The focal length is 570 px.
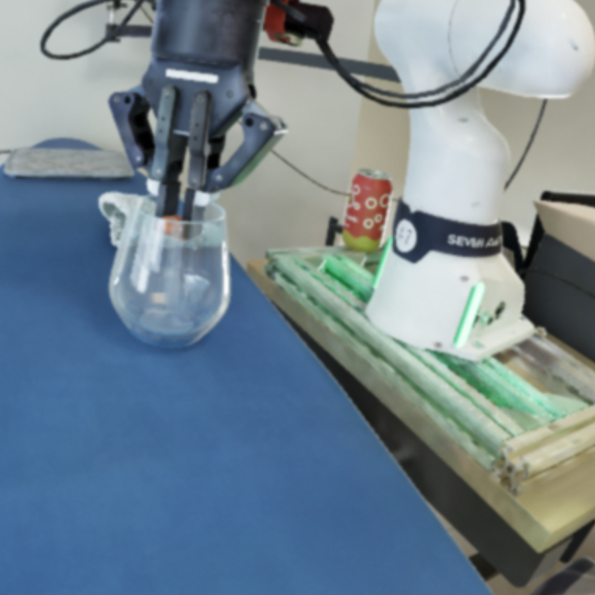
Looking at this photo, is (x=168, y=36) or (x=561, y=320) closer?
(x=168, y=36)

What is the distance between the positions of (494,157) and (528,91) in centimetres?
7.7

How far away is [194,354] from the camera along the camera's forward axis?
424 mm

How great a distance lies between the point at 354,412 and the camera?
39.9 cm

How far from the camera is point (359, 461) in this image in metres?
0.35

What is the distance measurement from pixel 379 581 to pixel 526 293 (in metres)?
0.65

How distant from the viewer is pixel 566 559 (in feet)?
2.04

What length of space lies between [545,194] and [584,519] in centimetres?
51.8

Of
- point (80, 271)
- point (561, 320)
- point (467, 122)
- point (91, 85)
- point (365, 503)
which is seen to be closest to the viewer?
point (365, 503)

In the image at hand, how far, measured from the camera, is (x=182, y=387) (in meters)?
0.38

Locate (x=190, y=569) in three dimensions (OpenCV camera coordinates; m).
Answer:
(-0.048, 0.128, 0.245)

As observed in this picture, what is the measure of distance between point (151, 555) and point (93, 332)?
21.8 cm

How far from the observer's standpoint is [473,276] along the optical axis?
0.58 meters

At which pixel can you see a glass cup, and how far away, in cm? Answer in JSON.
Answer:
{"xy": [176, 257], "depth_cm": 38.1}

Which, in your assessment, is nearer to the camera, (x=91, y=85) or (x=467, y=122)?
(x=467, y=122)

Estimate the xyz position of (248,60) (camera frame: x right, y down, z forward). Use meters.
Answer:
(-0.029, -0.154, 0.348)

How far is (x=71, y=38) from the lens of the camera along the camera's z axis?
3.355 ft

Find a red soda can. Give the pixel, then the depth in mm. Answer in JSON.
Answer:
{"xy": [362, 216], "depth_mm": 843}

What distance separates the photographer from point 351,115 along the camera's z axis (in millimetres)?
1399
